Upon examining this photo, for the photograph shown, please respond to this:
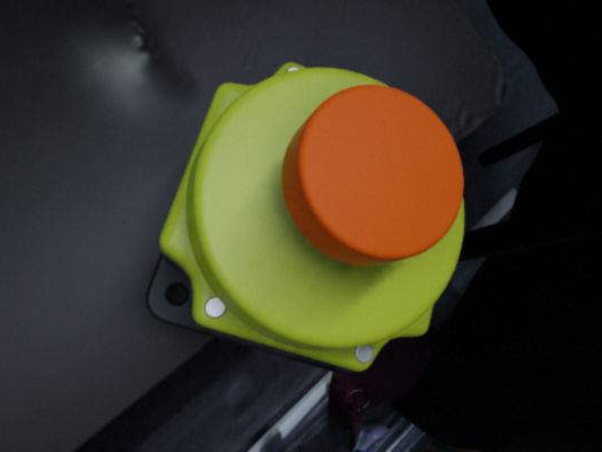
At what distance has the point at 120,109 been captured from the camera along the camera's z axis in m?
0.184

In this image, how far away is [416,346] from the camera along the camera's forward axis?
3.302ft

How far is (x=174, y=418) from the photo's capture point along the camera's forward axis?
3.115ft

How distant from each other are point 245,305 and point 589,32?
4.490 ft

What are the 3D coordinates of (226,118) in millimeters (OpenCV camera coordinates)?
(-19, -28, 128)

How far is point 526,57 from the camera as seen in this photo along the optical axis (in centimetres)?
134.9

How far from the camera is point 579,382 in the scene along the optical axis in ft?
2.126

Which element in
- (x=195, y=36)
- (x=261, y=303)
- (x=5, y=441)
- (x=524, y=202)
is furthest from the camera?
(x=524, y=202)

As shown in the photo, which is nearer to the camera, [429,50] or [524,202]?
[429,50]

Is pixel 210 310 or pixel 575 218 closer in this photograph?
pixel 210 310

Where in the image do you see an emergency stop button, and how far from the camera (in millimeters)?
[337, 255], 109 millimeters

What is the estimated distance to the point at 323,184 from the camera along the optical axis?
99 millimetres

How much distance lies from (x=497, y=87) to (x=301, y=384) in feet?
2.916

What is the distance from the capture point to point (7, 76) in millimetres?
176

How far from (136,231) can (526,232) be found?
486 millimetres

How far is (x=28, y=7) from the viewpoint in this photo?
0.598 ft

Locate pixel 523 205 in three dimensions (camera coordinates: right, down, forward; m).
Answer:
(0.515, -0.048, 1.119)

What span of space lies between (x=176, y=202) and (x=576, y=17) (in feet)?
4.462
